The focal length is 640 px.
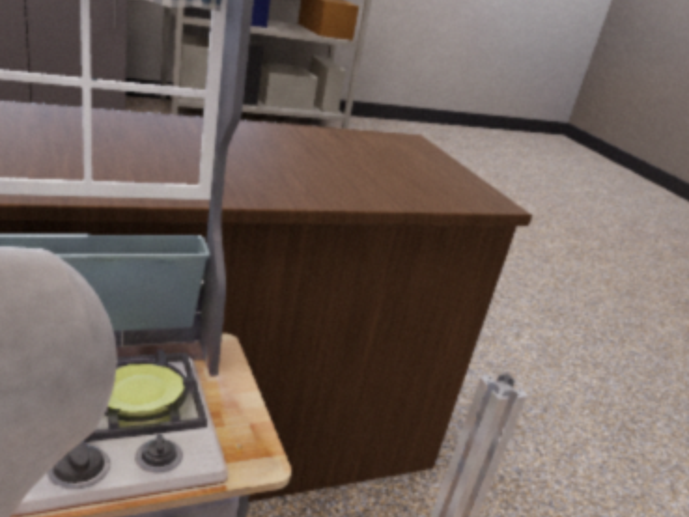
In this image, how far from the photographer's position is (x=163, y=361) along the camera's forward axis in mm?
803

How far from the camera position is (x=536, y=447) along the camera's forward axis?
64.75 inches

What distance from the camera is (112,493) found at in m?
0.636

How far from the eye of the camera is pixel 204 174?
2.594 ft

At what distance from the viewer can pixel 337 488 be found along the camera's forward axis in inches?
55.04

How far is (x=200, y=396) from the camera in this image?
0.784m

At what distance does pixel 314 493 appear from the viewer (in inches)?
54.04

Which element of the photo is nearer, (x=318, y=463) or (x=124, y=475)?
(x=124, y=475)

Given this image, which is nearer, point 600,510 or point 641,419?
point 600,510

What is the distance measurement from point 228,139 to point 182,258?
0.514 ft

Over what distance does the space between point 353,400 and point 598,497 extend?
0.710m

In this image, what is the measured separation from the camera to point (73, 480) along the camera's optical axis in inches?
24.82

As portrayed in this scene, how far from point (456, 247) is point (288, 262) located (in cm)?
32.7

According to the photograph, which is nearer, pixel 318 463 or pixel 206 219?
pixel 206 219

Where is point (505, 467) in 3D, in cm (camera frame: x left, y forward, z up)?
(-40.1, 155.3, -52.3)

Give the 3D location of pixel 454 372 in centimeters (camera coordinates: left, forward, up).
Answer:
(-23.9, 136.0, -24.7)

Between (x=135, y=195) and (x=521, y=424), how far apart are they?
4.305ft
